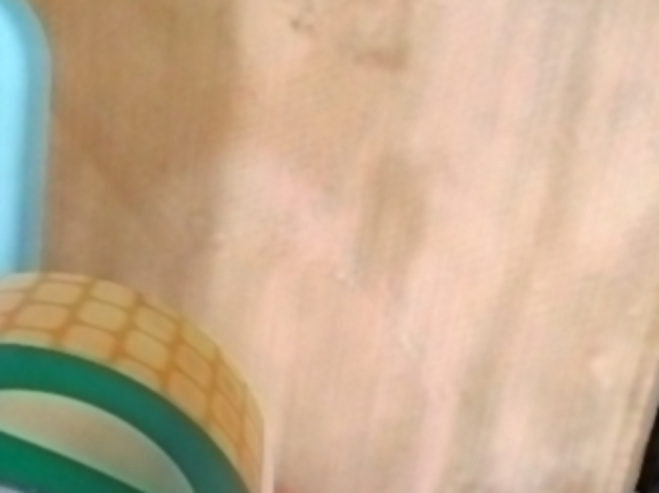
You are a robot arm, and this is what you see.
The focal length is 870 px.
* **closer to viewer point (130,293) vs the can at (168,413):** The can at (168,413)
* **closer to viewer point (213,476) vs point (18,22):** Point (213,476)
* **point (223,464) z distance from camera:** 10.1cm
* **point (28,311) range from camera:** 10.7cm
